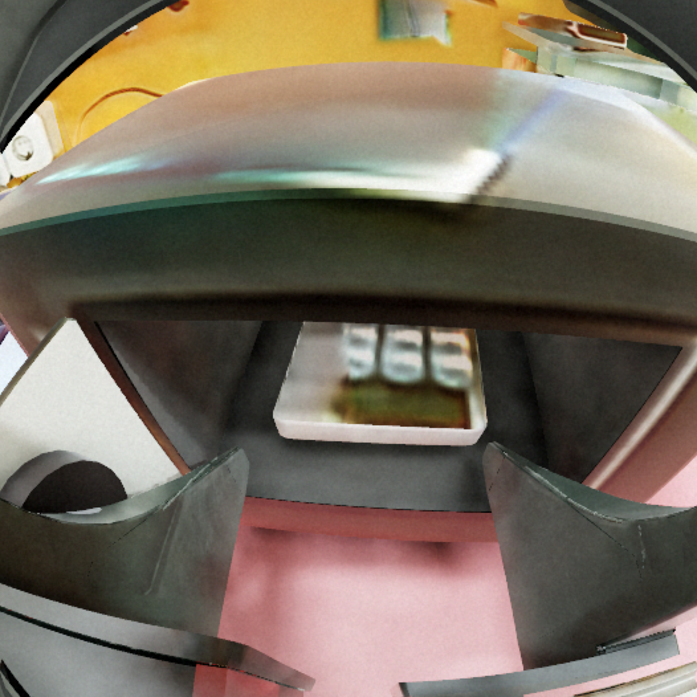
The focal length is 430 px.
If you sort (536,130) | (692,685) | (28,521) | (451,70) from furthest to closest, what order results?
(451,70) → (536,130) → (28,521) → (692,685)

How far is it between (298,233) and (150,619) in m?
0.086

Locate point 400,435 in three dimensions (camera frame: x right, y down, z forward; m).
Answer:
(0.018, 0.029, 0.143)

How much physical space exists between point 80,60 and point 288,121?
0.311 feet

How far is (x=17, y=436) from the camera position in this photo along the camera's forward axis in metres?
0.072

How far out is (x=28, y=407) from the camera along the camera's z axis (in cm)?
7.4

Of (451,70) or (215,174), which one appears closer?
(215,174)

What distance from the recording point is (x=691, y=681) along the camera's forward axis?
2.3cm

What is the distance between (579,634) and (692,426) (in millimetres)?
70

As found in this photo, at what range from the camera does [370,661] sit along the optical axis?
0.138 meters

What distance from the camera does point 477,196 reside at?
0.062 metres

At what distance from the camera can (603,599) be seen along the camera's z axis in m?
0.061

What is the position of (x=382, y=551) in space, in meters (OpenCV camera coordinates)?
(0.015, 0.089, 0.173)

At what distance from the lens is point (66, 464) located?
7.7 cm

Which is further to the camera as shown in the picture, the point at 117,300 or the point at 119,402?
the point at 119,402

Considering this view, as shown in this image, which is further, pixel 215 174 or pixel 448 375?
pixel 448 375

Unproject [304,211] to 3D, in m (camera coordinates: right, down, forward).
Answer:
(-0.007, -0.022, 0.067)

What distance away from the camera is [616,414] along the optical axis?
0.347 ft

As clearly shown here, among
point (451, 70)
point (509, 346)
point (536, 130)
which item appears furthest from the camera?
point (509, 346)

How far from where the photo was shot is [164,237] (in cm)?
7.2

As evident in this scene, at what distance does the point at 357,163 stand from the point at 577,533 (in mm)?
85

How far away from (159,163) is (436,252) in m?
0.062
